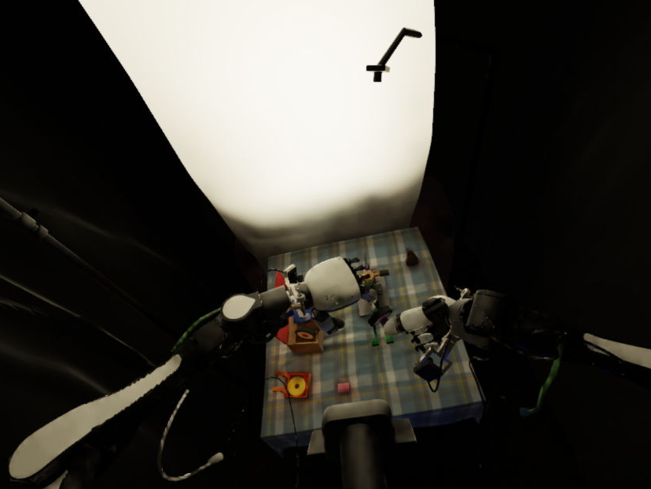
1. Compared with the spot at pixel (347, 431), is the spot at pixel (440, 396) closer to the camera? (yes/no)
No.
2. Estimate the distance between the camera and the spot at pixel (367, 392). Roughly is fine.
About 76 cm.
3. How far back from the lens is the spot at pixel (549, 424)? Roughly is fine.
About 125 cm.
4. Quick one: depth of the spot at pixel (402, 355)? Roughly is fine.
About 79 cm.
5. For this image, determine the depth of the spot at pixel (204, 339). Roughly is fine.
About 53 cm.
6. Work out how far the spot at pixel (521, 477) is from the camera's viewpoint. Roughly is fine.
About 117 cm.
